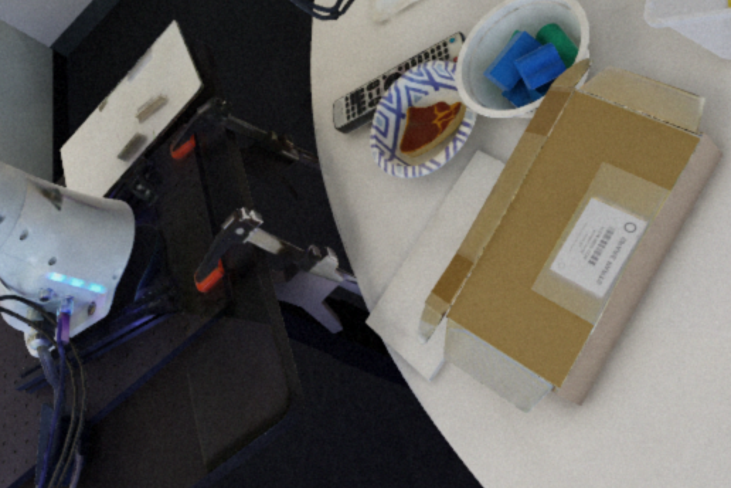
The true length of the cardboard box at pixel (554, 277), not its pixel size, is 32 cm.
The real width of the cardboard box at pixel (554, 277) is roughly 16 cm.
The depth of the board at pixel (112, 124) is 122 cm.
